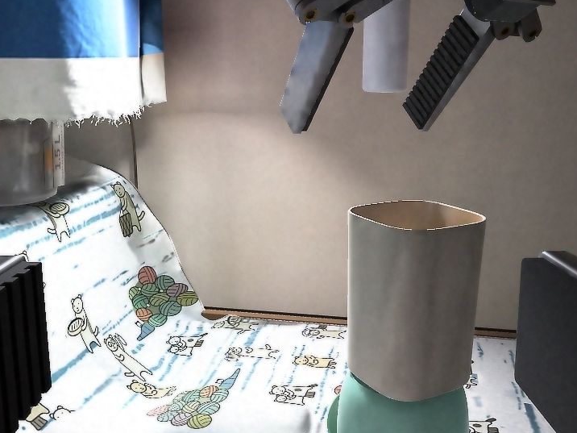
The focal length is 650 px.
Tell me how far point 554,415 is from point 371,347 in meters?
0.300

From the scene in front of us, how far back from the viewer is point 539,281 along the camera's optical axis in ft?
0.299

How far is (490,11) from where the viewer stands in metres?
0.252

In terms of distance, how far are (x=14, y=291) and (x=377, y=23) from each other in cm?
56.1

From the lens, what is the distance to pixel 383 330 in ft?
1.214

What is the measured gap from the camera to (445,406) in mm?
380

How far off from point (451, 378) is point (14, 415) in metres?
0.330

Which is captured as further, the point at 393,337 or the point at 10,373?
the point at 393,337

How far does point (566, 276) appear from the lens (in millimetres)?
87

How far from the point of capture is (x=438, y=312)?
364 mm

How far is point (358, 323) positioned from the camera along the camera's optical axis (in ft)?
1.283

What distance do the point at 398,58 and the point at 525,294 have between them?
0.540 metres

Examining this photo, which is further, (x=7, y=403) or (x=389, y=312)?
(x=389, y=312)

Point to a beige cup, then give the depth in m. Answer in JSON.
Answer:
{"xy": [408, 287], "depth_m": 0.355}

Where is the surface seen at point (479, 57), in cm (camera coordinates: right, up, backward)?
(9.8, 8.2, -33.3)

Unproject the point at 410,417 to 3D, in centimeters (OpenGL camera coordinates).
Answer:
(7.1, -11.7, -37.5)

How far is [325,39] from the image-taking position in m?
0.287

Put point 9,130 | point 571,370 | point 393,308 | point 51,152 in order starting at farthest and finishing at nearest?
point 51,152
point 9,130
point 393,308
point 571,370
